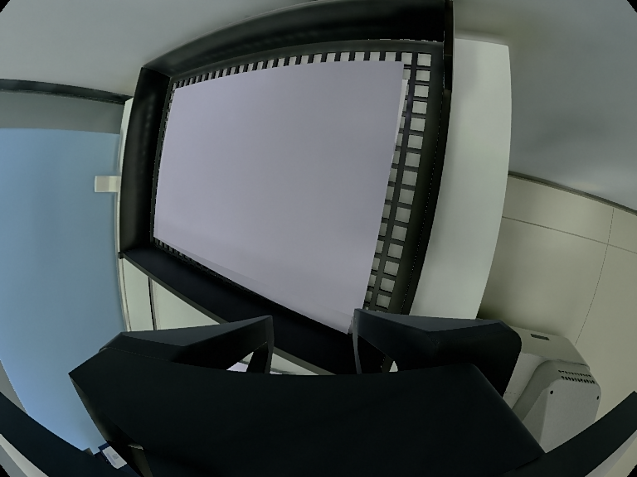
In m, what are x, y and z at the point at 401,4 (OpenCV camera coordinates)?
(0.058, -0.162, 0.130)

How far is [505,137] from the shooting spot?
152 millimetres

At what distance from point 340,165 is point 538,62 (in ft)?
0.729

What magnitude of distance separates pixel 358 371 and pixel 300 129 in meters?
0.192

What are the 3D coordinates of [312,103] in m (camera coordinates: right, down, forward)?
(-0.005, -0.115, 0.209)

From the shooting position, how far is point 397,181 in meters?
0.190

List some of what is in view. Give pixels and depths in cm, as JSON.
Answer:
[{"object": "black letter tray", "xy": [235, 49], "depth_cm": 22.8}, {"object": "white paper", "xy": [334, 319], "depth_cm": 22.5}]

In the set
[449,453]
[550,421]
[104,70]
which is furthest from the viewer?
[550,421]

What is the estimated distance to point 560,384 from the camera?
0.412m

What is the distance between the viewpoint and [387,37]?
0.574ft

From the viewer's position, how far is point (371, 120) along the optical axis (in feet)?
0.621

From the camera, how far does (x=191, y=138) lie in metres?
0.282

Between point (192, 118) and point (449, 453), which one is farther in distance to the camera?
point (192, 118)

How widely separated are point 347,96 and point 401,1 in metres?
0.089

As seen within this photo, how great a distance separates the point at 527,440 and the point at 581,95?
1.133ft

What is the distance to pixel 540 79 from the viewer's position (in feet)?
0.580

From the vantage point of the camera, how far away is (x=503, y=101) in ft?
0.483

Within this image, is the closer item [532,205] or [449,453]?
[449,453]
